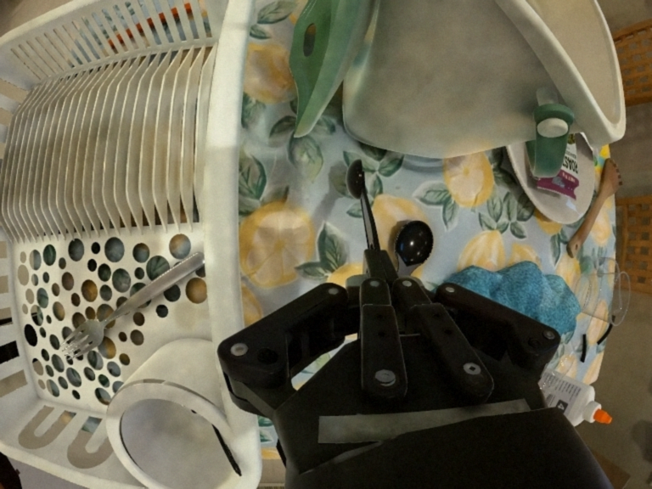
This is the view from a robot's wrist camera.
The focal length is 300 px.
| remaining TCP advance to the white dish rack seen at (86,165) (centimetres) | 8 |
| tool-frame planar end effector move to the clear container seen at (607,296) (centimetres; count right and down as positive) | (36, 10) |
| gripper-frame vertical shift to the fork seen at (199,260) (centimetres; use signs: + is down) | 4 |
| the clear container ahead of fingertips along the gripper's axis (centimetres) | 7 |
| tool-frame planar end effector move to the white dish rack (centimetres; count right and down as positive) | (-26, -6) |
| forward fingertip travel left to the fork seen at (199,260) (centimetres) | 8 |
